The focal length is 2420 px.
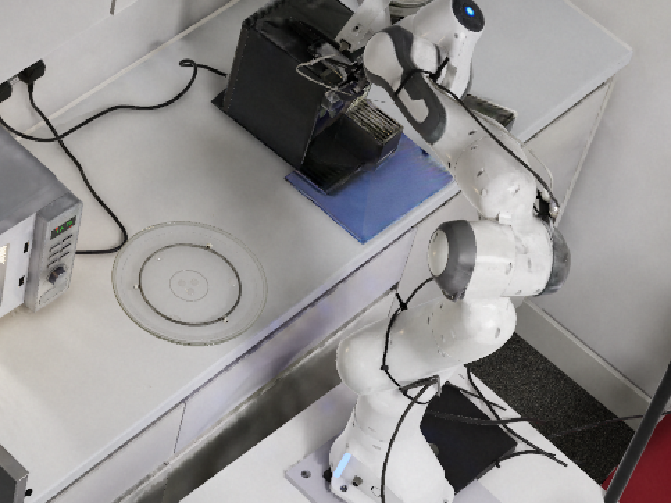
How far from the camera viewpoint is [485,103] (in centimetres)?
447.9

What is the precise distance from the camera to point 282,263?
165.79 inches

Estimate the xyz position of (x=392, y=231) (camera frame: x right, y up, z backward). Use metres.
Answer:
(0.101, 0.036, -4.306)

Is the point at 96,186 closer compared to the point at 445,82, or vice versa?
the point at 445,82

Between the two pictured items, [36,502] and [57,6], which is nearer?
[57,6]

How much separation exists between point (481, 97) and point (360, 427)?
83.7cm

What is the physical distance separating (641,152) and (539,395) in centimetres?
69.8

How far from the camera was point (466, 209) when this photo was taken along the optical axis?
4.553 meters

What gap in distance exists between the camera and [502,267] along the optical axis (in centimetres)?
355.0

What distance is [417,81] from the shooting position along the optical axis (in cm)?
371.0

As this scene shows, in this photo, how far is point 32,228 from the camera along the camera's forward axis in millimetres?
3880

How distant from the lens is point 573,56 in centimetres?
467.2

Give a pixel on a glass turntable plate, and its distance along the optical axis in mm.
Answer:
[204, 336], 4061 mm

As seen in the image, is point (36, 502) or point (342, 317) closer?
point (36, 502)

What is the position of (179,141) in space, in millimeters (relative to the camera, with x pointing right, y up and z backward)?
(-279, 198, -4345)

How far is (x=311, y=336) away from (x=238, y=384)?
0.204 metres

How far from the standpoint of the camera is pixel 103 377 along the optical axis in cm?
398.6

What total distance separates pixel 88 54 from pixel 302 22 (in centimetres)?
38.4

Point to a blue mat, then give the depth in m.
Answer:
(370,210), 4.319 m
